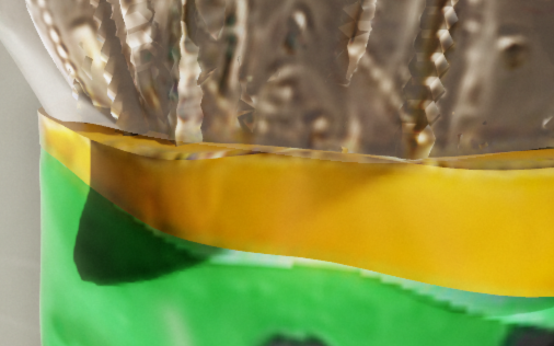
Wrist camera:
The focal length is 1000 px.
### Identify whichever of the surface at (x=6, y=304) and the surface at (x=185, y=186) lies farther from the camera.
the surface at (x=6, y=304)

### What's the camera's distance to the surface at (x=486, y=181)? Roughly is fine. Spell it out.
eight centimetres

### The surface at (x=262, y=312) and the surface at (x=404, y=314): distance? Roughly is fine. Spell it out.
one centimetre

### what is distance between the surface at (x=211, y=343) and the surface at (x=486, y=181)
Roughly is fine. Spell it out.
three centimetres

